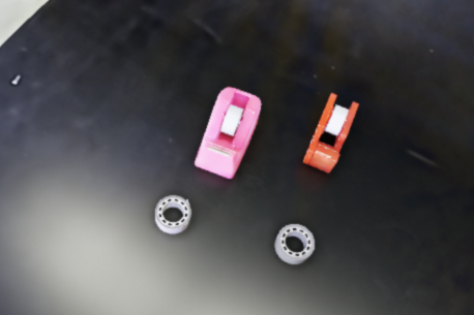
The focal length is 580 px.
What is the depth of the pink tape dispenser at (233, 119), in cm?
70.0
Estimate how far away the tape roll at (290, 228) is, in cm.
63.8
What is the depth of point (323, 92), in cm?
76.9
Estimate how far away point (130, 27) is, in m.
0.797
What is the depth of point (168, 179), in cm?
69.5
